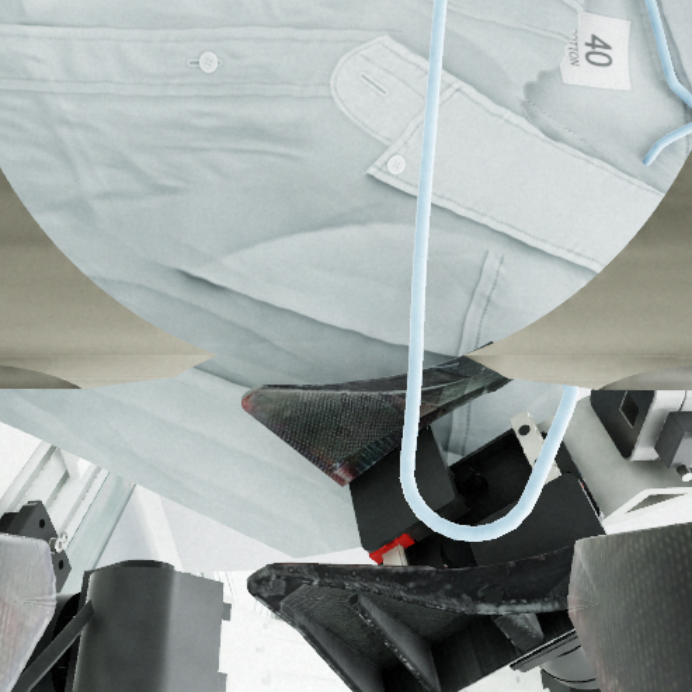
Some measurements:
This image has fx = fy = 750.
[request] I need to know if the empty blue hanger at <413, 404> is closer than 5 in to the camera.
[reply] No
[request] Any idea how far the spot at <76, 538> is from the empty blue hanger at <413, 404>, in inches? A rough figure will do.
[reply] ~19 in
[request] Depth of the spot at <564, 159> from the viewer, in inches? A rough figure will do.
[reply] ~14 in
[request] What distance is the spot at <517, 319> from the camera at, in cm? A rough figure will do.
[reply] ~38 cm
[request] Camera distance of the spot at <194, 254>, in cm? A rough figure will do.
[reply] ~38 cm
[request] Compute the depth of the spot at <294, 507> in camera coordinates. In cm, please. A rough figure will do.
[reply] ~41 cm
